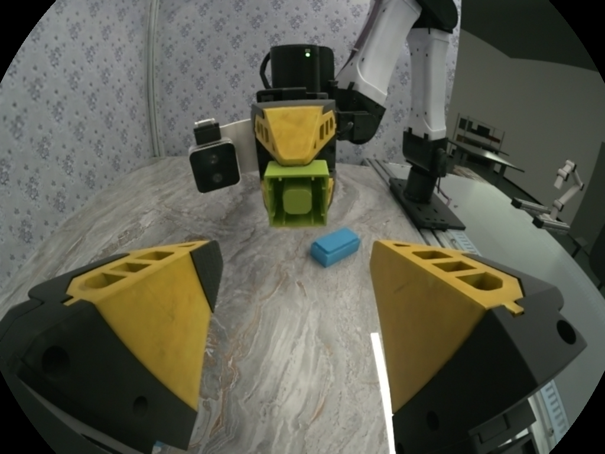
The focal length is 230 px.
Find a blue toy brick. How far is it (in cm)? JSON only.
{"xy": [328, 253], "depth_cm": 27.7}
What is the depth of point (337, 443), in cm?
11.9
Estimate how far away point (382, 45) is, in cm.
21.9
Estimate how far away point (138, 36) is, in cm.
41.1
